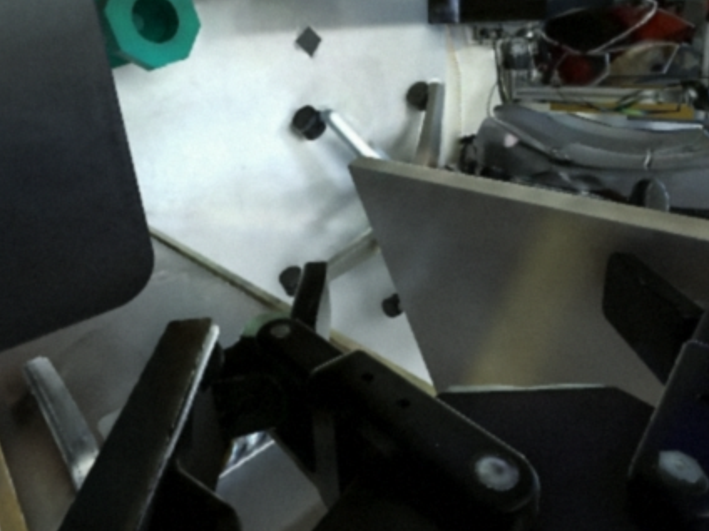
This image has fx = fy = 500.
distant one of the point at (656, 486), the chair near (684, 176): chair near (684, 176)
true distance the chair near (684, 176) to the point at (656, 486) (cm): 99.6
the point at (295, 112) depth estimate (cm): 108.7
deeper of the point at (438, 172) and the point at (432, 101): point at (432, 101)
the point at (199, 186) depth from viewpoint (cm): 98.9
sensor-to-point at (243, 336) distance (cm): 12.4
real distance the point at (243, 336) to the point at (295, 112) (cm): 103.5
